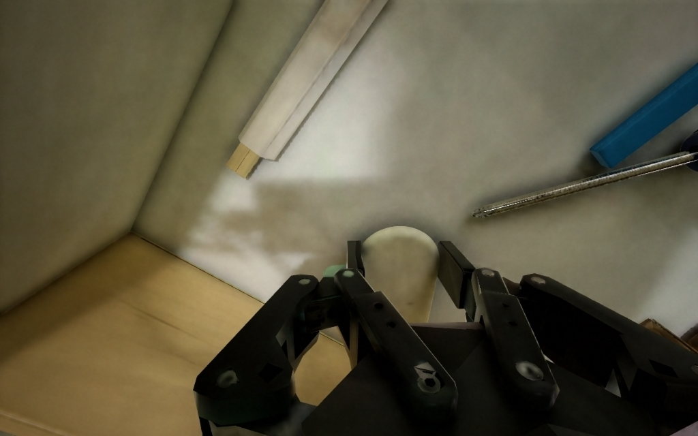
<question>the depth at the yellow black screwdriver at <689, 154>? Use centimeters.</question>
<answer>It's roughly 13.1 cm from the lens.</answer>
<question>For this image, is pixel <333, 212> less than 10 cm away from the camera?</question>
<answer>nope</answer>
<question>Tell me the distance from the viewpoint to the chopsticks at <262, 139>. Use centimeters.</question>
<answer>I'd say 14.0 cm.</answer>
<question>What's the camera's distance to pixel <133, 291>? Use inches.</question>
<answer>Estimated at 5.7 in.</answer>
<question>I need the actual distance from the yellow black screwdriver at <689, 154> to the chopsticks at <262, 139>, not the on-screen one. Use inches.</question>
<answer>They're about 8.0 in apart.</answer>
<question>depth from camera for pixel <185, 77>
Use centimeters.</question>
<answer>I'd say 12.3 cm.</answer>
